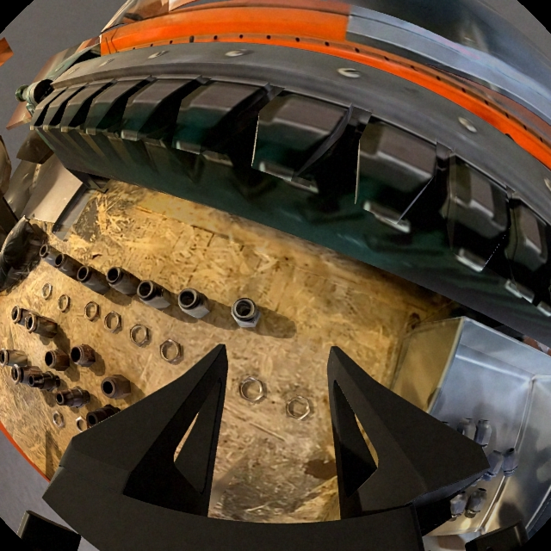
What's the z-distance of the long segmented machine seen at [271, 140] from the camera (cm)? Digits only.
9.4

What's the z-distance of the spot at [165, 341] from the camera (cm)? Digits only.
26.0

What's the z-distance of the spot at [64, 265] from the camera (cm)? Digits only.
25.3

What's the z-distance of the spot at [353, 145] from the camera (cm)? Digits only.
11.0

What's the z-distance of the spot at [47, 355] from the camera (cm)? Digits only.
22.5

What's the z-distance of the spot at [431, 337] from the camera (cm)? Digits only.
20.3

